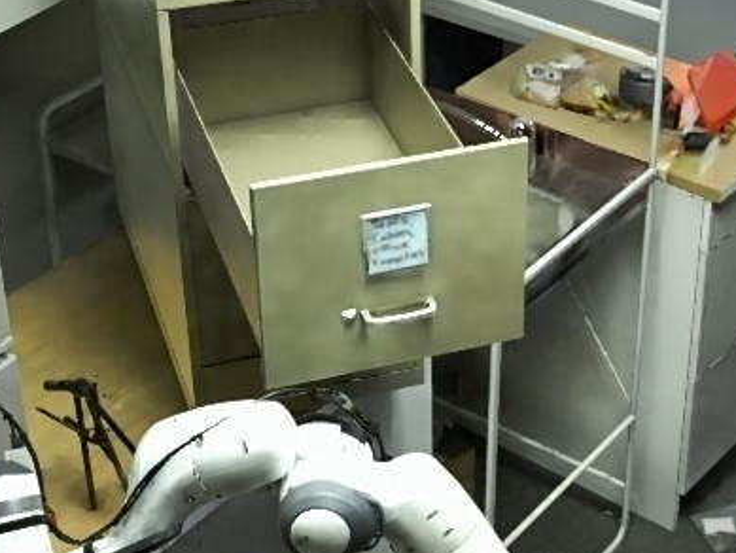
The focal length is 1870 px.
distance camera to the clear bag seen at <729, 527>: 13.5 ft
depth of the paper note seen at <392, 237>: 7.6 ft
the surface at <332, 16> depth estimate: 9.4 ft
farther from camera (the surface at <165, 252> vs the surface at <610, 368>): the surface at <610, 368>
